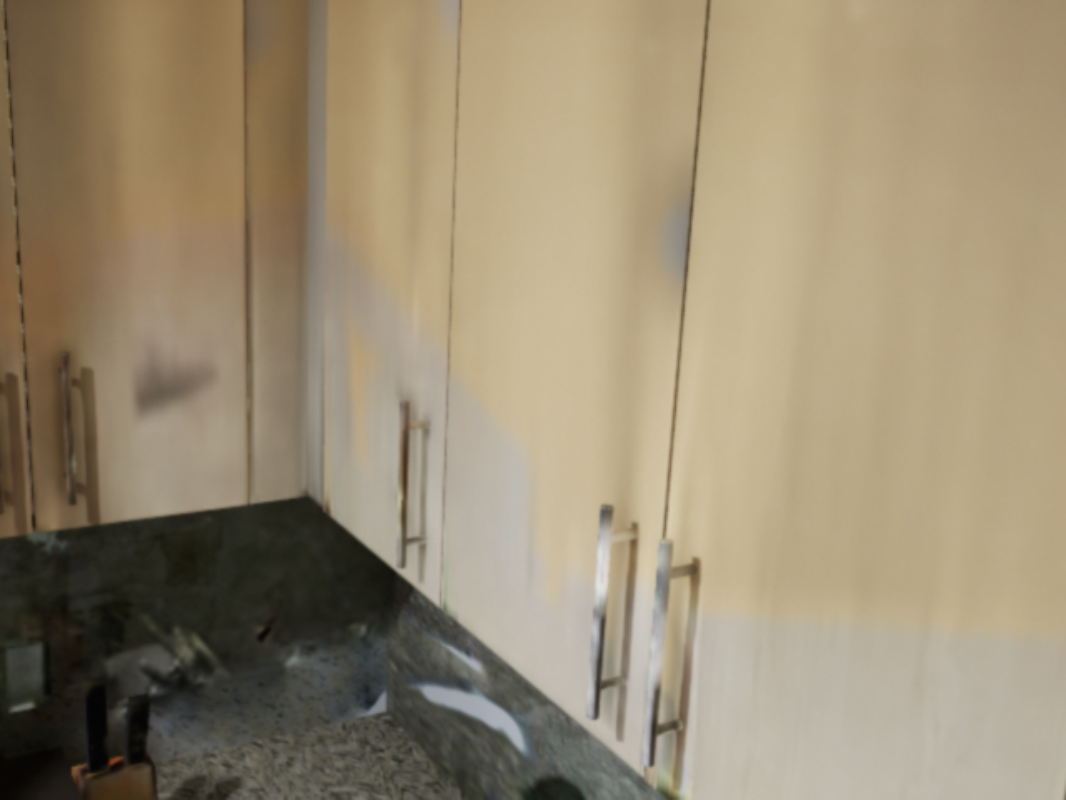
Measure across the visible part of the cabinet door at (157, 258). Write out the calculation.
Actual size ≈ 29.3 cm
Endpoints: (18, 266), (246, 254)
Size in pixels = sqrt((246 - 18)^2 + (266 - 254)^2) = 228 px
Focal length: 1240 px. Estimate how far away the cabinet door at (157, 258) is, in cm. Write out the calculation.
Distance from the camera = focal length * actual size / size in pixels = 1240 * 29.3 / 228 = 159.4 cm
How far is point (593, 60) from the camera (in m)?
1.083
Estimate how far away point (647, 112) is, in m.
1.025
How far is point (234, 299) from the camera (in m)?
1.690
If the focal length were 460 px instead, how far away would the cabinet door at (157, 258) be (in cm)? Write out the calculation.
Distance from the camera = focal length * actual size / size in pixels = 460 * 29.3 / 228 = 59.1 cm
